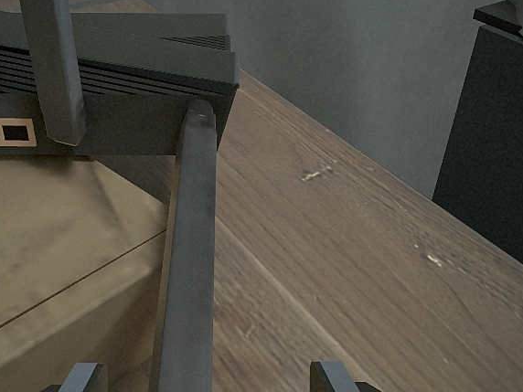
[INFO] the spot at column 146, row 162 relative to gripper: Left by 0.04m, up by 0.05m, forward by 0.23m
[INFO] Euclidean distance to the spot at column 502, row 282 from fingertips: 0.20m
[INFO] the spot at column 111, row 206 sideways correction: Left by 0.04m
